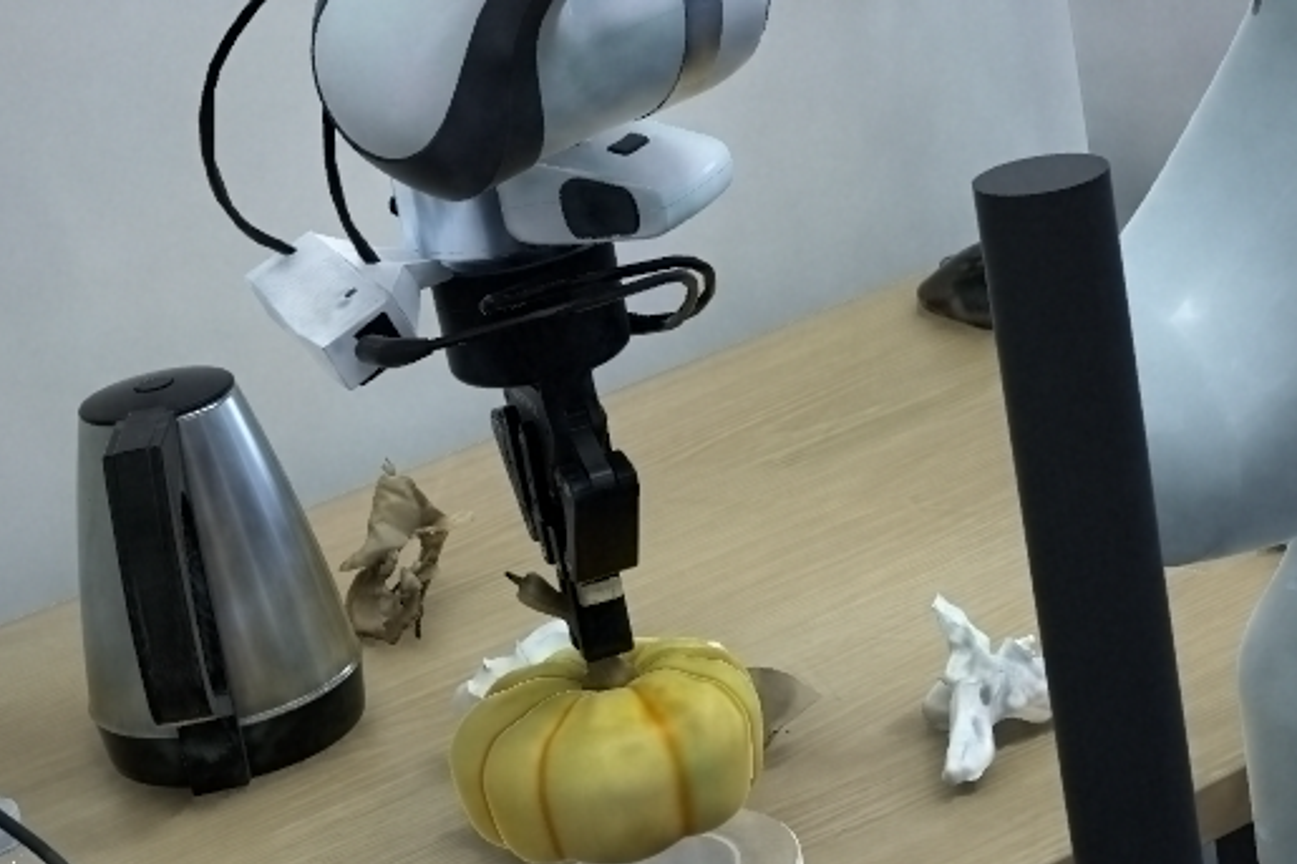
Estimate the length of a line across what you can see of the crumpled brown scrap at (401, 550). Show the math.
Actual span ~ 8.3 cm
Endpoints: (363, 636), (426, 496)
Apparent span = sqrt((426 - 363)**2 + (636 - 496)**2) = 154 px
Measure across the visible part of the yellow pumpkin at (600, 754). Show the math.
Actual span ~ 12.9 cm
Endpoints: (451, 773), (762, 734)
Apparent span = sqrt((762 - 451)**2 + (773 - 734)**2) = 313 px
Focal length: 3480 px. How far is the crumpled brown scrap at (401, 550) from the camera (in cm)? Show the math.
Depth = focal length * actual span / apparent span = 3480 * 8.3 / 154 = 187.6 cm
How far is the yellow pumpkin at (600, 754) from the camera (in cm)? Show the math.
Depth = focal length * actual span / apparent span = 3480 * 12.9 / 313 = 143.4 cm
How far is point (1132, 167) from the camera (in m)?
2.248
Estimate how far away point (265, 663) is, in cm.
170.2
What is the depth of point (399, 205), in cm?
135.8
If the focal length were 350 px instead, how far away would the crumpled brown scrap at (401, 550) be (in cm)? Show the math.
Depth = focal length * actual span / apparent span = 350 * 8.3 / 154 = 18.9 cm
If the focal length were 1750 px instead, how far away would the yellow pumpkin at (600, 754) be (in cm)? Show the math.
Depth = focal length * actual span / apparent span = 1750 * 12.9 / 313 = 72.1 cm
